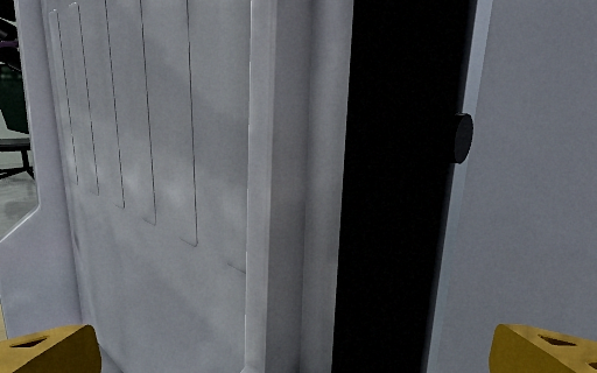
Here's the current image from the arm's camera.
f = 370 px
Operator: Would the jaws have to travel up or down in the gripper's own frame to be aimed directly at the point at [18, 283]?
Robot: It's down.
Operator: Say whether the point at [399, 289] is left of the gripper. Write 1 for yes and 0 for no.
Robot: 0
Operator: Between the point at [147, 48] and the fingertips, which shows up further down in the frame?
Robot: The fingertips are further down in the frame.
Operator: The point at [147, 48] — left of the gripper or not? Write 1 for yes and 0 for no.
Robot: 1
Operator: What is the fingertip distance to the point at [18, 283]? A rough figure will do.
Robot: Around 37 centimeters to the point at [18, 283].
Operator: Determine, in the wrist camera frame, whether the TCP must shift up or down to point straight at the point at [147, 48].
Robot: Looks like up.
